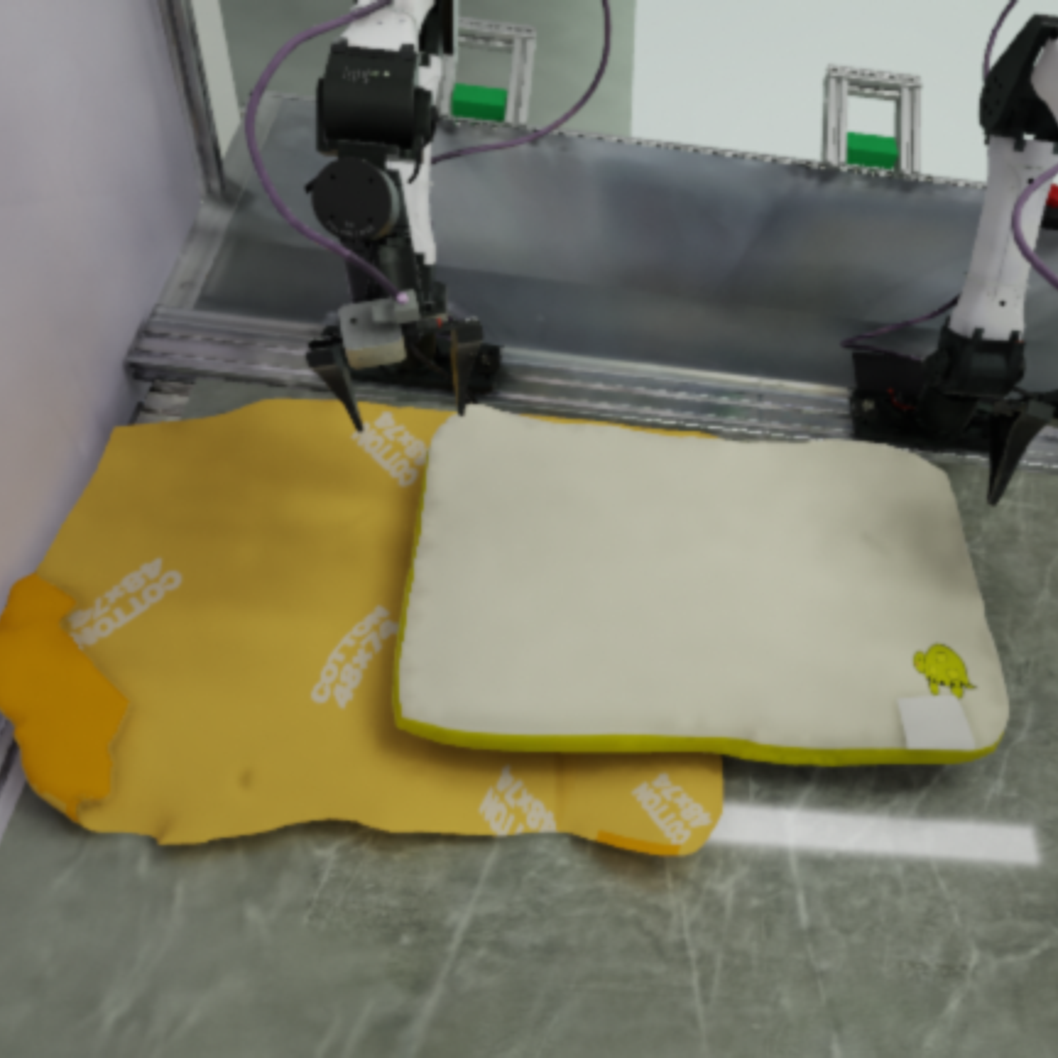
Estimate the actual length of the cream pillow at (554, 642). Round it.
Maybe 52 cm.
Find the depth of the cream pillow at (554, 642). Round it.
Somewhere near 89 cm.
